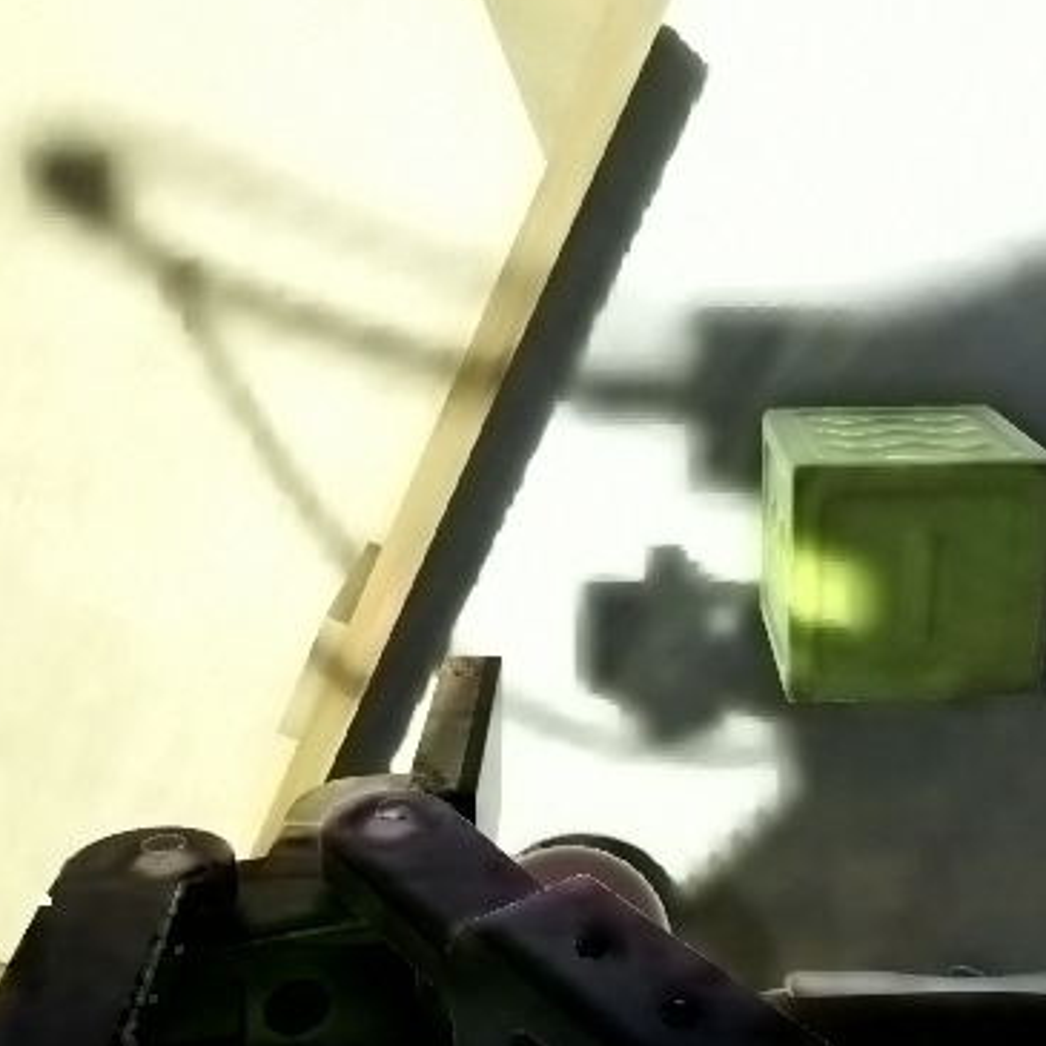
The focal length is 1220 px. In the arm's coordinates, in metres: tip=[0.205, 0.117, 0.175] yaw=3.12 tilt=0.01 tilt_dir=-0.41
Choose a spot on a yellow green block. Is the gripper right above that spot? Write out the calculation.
Yellow green block: at (892, 565)
Spot straight below the gripper: (723, 449)
Error right in the image ≈ 0.031 m
Error up in the image ≈ -0.010 m
Image right, in the arm's axes = (cos(yaw), sin(yaw)) = (cos(3.12), sin(3.12)) = (-1.000, 0.022)
Image up, in the arm's axes = (-sin(yaw), cos(yaw)) = (-0.022, -1.000)
Move = error right · image right + error up · image up = 0.031 · (-1.000, 0.022) + (-0.010) · (-0.022, -1.000) = (-0.031, 0.011) m
Goal = tip + move = (0.205, 0.117) + (-0.031, 0.011) = (0.174, 0.128) m
Distance to move = √((-0.031)² + 0.011²) = 0.033 m
Lined up (within 0.02 m)? 0.033 ≥ 0.02, so no
